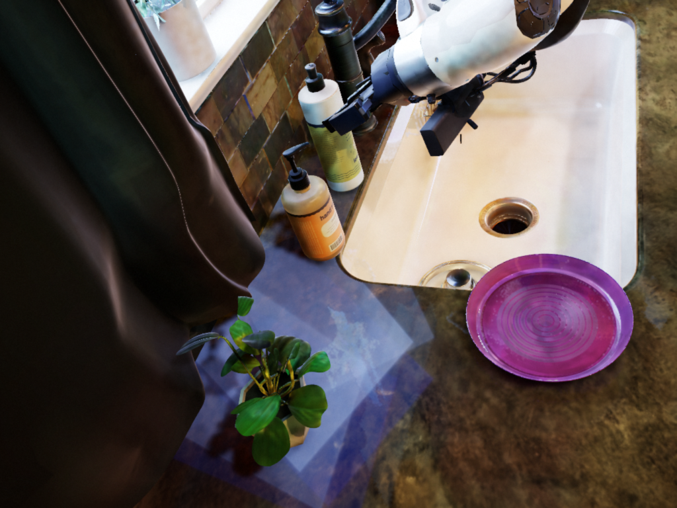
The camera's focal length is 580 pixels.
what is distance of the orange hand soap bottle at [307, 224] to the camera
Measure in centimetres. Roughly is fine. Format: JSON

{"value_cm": 81}

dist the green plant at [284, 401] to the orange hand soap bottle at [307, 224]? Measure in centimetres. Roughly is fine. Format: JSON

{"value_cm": 27}

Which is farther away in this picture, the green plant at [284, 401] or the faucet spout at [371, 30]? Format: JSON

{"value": "faucet spout"}

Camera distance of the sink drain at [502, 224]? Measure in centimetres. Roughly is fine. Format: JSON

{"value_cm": 120}

